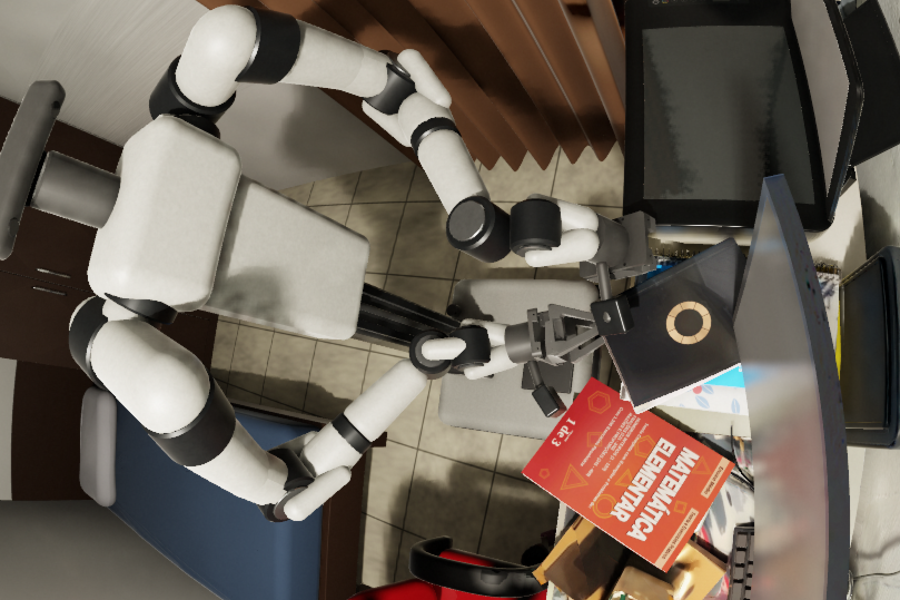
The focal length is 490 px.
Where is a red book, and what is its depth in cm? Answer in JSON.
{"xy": [620, 478], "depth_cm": 64.2}
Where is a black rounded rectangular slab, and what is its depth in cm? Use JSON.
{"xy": [868, 305], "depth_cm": 46.2}
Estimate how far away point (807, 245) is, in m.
0.199
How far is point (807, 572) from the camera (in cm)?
22.2
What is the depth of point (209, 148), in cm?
41.6
